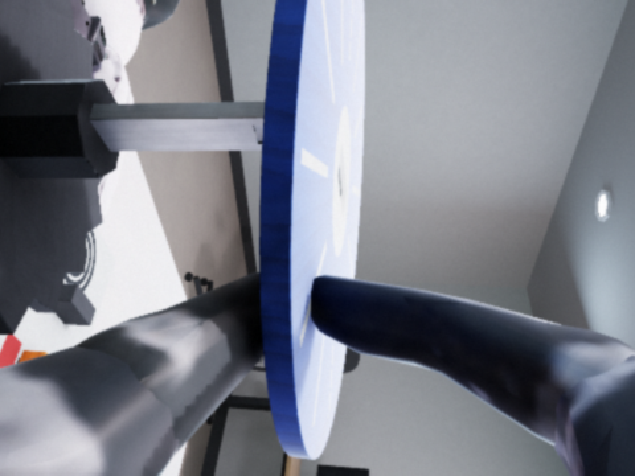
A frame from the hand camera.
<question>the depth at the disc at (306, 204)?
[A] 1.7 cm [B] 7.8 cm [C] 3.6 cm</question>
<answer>[B] 7.8 cm</answer>
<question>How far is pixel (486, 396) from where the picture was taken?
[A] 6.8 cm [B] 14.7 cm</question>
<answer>[A] 6.8 cm</answer>
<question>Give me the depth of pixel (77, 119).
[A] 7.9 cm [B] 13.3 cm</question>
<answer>[B] 13.3 cm</answer>
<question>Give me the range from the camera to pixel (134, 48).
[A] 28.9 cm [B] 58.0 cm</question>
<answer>[A] 28.9 cm</answer>
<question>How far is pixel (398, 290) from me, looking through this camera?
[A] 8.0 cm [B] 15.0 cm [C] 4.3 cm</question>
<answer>[A] 8.0 cm</answer>
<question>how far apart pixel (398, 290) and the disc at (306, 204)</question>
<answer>1.8 cm</answer>
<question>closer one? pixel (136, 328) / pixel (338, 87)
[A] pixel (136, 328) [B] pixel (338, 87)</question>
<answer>[A] pixel (136, 328)</answer>
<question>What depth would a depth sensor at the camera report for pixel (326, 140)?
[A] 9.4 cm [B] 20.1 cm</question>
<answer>[A] 9.4 cm</answer>
